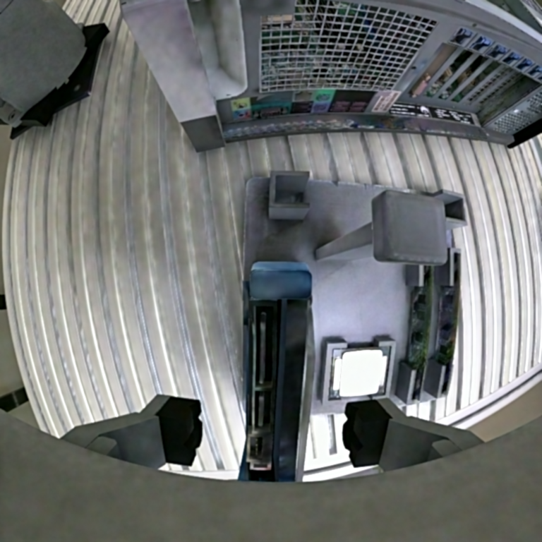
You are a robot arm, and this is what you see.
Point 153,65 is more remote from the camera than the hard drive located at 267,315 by 2.9 cm.
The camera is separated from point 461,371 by 24.4 cm.
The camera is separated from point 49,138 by 22.9 cm.
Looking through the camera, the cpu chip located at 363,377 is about 21.1 cm away.
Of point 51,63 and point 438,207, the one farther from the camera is point 51,63.
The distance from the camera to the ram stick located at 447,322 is 21.0 cm.
